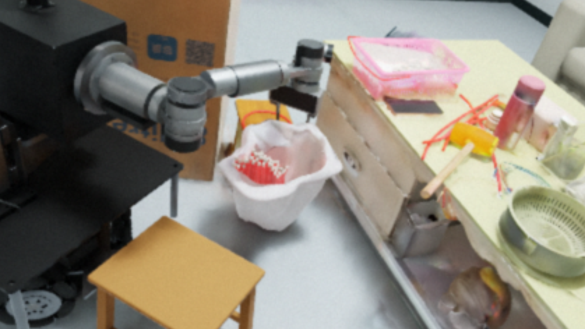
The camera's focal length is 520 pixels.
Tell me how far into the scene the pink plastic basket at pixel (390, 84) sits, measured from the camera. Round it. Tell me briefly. That's 146 cm.
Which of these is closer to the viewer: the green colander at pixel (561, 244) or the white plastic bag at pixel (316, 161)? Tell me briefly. Should be the green colander.
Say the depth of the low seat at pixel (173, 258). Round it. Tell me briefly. 123 cm, roughly.
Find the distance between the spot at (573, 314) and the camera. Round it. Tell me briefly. Maybe 98 cm.
